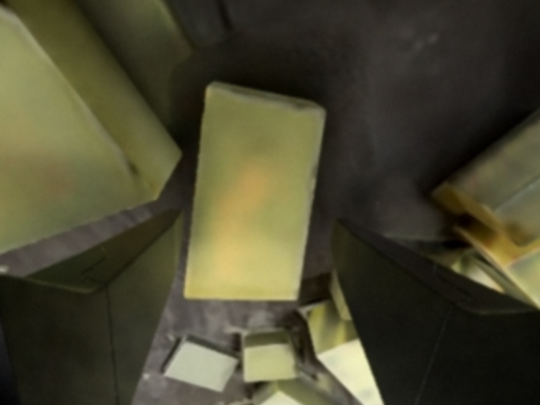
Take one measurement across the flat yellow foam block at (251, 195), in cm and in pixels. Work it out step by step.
Actual span: about 3.5 cm
Edges: (194, 189), (312, 202)
Apparent span = sqrt((312 - 194)^2 + (202 - 189)^2) = 119 px
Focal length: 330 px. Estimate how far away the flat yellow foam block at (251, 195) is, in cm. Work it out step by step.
Distance from the camera = focal length * actual span / apparent span = 330 * 3.5 / 119 = 9.7 cm
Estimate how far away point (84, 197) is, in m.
0.07
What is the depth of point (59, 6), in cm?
8.2
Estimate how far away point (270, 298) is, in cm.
11.1
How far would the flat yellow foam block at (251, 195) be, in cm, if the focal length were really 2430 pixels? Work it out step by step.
Distance from the camera = focal length * actual span / apparent span = 2430 * 3.5 / 119 = 71.5 cm
